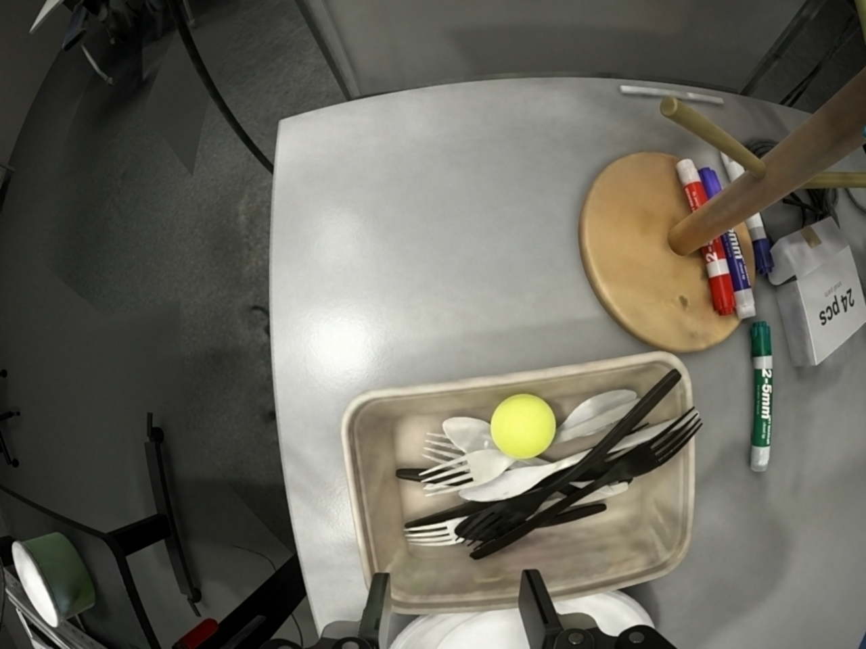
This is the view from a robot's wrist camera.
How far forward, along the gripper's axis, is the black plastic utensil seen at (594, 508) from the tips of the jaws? 102mm ahead.
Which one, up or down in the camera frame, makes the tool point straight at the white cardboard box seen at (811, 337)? Nudge it up.
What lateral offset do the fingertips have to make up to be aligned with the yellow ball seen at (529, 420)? That's 45mm right.
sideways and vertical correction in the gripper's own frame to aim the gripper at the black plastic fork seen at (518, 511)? It's 47mm right and 18mm down in the gripper's frame.
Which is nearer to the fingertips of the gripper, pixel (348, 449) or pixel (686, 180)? The closer one is pixel (348, 449).
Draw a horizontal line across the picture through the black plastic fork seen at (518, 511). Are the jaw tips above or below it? In the picture, the jaw tips are below the black plastic fork seen at (518, 511).
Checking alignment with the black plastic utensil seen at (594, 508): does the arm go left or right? Confirmed: right.
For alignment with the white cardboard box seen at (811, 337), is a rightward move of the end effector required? yep
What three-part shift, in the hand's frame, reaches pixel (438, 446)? 5mm left, 19mm up and 127mm forward, gripper frame.
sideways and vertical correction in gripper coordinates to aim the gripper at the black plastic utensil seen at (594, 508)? Move the gripper 106mm right and 26mm down.
